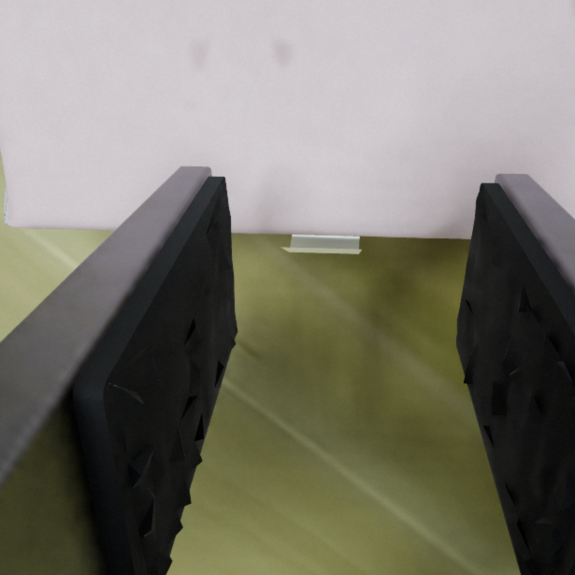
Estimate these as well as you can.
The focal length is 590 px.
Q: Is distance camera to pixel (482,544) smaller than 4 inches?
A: No
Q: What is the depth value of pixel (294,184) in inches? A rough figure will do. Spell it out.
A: Four inches
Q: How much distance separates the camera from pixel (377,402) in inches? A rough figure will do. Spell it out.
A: Eight inches
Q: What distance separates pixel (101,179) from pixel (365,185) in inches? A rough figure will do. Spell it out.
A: Two inches
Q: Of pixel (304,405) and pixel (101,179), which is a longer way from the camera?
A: Pixel (304,405)
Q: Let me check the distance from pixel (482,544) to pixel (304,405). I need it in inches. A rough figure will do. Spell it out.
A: Three inches
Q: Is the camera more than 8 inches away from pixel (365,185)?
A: No
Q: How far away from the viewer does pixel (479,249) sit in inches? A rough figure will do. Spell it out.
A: Three inches
